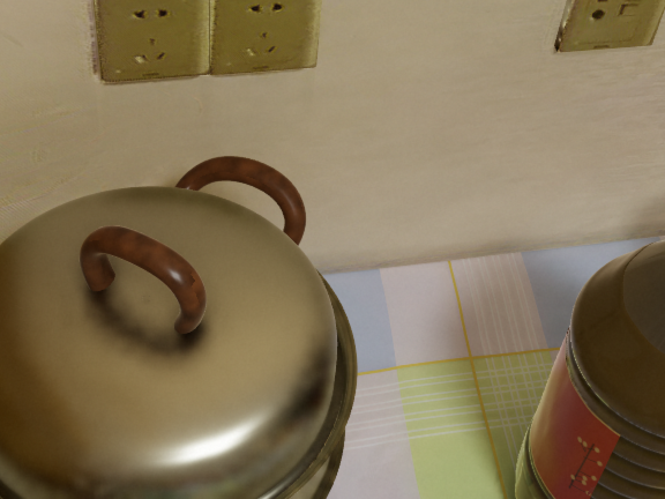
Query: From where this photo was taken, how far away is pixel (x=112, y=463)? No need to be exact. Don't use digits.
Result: Seventy centimetres
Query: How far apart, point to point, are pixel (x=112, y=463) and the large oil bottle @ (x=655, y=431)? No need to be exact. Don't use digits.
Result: Thirty-six centimetres
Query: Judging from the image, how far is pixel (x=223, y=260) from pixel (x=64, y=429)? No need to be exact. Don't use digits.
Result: Sixteen centimetres
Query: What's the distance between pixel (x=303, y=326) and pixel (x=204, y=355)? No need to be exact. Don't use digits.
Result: Seven centimetres
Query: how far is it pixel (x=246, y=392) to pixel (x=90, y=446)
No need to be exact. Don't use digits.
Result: Ten centimetres
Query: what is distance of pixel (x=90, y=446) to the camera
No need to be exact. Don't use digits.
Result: Seventy centimetres
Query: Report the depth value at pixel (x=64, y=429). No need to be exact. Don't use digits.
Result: Seventy-one centimetres
